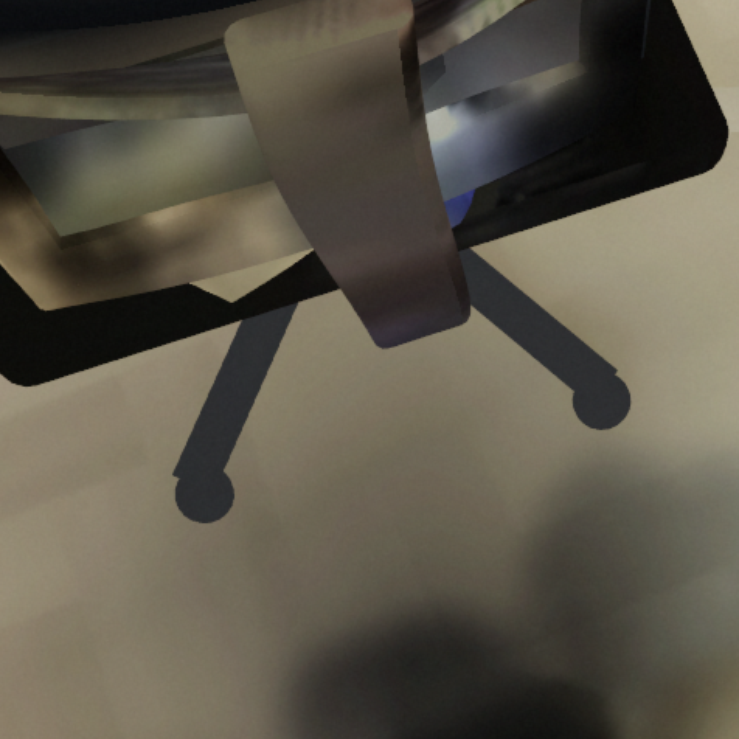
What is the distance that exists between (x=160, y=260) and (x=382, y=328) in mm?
127

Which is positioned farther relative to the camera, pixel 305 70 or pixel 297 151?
pixel 297 151

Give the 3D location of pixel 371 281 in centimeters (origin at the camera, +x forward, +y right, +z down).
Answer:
(59.1, 0.1, -4.4)

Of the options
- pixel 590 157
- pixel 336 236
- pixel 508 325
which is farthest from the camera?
pixel 508 325

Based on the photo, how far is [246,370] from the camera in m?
1.05

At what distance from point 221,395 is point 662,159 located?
1.574 feet

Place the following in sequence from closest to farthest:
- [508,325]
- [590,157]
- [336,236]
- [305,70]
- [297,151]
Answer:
1. [305,70]
2. [297,151]
3. [336,236]
4. [590,157]
5. [508,325]

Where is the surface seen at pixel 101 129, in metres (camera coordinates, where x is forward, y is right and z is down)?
(0.591, -0.132, -0.118)

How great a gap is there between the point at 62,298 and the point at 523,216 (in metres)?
0.28

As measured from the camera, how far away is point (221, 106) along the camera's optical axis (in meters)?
0.46

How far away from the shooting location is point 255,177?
0.62 m

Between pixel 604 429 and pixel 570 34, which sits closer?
pixel 570 34

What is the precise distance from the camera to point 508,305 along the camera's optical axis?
1.04m

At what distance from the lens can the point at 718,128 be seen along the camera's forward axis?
28.04 inches

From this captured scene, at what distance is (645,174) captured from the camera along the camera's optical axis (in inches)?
28.29

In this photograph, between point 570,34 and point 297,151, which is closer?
point 297,151

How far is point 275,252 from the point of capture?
64.9 centimetres

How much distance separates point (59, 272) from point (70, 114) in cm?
19.1

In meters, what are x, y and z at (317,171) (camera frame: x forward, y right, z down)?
(0.478, -0.021, -0.080)

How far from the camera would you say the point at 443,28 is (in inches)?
18.35

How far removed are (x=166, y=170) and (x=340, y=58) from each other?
0.722 feet

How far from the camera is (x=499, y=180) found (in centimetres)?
71.2

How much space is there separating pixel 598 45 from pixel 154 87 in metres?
0.26
